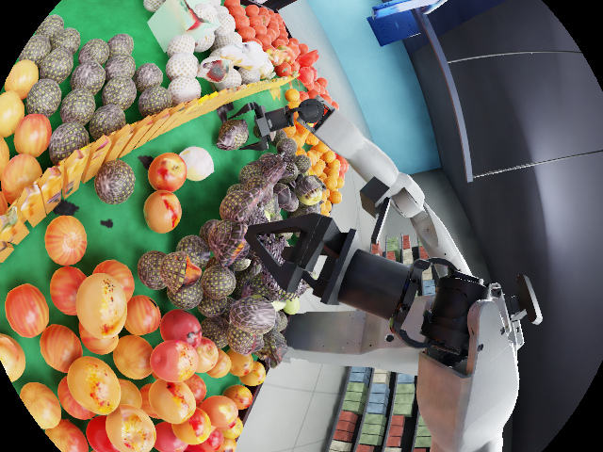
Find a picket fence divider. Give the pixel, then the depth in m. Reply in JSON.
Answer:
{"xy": [91, 154], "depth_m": 0.199}

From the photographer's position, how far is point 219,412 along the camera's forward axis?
306 mm

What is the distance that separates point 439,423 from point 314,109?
2.051 feet

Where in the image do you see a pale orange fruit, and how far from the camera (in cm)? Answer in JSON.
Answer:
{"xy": [92, 298], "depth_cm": 17.9}

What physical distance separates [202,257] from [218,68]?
452 millimetres

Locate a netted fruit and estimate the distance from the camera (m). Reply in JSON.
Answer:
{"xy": [227, 246], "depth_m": 0.386}

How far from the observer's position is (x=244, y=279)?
54.0cm

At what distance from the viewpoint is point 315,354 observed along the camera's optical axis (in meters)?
0.765

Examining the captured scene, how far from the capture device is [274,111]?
1.759ft

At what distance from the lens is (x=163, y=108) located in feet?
1.163

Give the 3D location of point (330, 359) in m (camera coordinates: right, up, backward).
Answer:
(0.110, -0.509, -0.762)

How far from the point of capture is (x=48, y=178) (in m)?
0.132

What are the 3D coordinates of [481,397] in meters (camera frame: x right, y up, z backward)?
(0.156, -0.149, -0.111)

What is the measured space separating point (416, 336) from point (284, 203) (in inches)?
22.18

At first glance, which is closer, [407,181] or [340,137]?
[340,137]

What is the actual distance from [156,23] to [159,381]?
844mm

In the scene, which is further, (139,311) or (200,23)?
(200,23)

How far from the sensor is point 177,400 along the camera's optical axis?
0.234m

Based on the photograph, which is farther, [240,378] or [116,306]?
[240,378]

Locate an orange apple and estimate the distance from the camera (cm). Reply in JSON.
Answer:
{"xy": [174, 396], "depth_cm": 23.6}

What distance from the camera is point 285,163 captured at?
0.544 meters
